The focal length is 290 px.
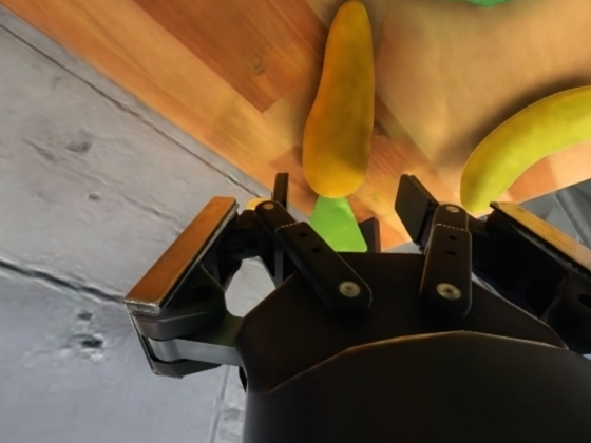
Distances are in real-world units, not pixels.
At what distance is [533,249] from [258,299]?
0.15 metres

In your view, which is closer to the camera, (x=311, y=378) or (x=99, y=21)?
(x=311, y=378)

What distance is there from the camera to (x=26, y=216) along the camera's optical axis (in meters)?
0.12

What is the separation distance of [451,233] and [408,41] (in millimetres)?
106

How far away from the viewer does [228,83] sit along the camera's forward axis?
171 millimetres

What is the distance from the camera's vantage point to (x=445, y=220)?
11.5cm

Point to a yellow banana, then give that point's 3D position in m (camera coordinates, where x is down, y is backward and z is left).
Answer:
[511, 141], at (-0.044, -0.169, -0.120)

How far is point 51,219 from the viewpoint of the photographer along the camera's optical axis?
12.7 cm

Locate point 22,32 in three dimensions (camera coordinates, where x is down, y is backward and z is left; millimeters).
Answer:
(-95, -146, 138)

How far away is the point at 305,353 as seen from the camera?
0.220 ft

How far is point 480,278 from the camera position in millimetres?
126

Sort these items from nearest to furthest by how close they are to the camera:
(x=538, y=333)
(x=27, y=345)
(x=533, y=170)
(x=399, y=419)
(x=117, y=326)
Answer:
(x=399, y=419)
(x=538, y=333)
(x=27, y=345)
(x=117, y=326)
(x=533, y=170)

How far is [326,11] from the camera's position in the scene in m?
0.14

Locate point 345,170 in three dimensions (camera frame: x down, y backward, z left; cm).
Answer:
(-3.0, -17.4, -2.9)

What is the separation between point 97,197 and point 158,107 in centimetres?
7.4

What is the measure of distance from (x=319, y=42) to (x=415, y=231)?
106 mm

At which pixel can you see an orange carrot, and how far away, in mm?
[324, 146], 168 mm

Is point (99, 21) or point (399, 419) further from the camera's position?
point (99, 21)

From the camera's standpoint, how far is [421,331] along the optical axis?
0.240 feet
